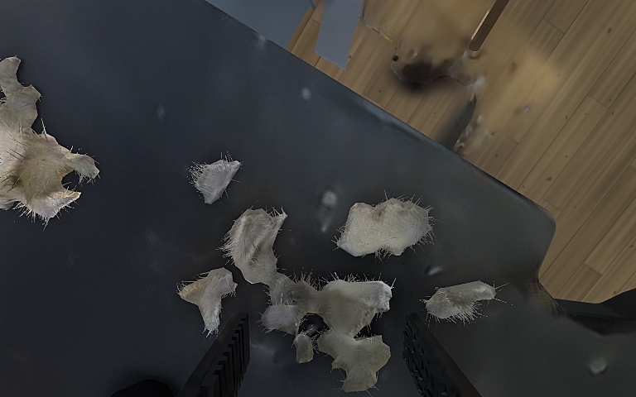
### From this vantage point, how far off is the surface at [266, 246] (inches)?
4.8 in.

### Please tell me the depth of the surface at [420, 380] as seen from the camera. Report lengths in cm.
9.7 cm.

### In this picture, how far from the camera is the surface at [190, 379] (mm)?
77 mm.

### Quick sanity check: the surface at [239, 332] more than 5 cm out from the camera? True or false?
True.

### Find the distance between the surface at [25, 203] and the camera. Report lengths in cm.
11.9 cm.

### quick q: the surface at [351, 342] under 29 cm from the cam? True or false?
True.

